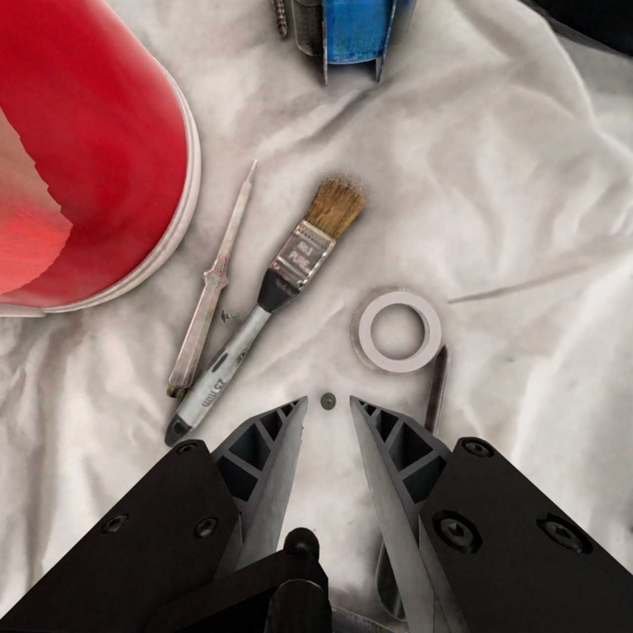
Q: Calculate the distance from the point at (323, 222) to the black screwdriver at (438, 388). No need to be exact.
A: Approximately 10 cm.
Q: Measure the straight-line distance from the white tape roll at (409, 368) to the paint brush at (321, 226). No need to be exact.
A: Approximately 9 cm.
Q: Taking 18 cm as the threshold, is the paint brush at (321, 226) beyond it from the camera?
A: Nope.
Q: From where the camera stands, is the black screwdriver at (438, 388) or the point at (11, 180) closer?
A: The point at (11, 180).
Q: Tell me the distance from the viewpoint to the point at (387, 292). No need to be exact.
A: Approximately 12 cm.
Q: What's the distance between the slim whitish screwdriver at (179, 375) and the point at (387, 292)? No need to be exact.
A: Approximately 12 cm.
Q: From where this photo was taken, how far away is the slim whitish screwdriver at (179, 375)? No need to be exact.
A: Approximately 12 cm.
Q: Say the depth of the white tape roll at (409, 368). No need to be exact.
A: Approximately 11 cm.
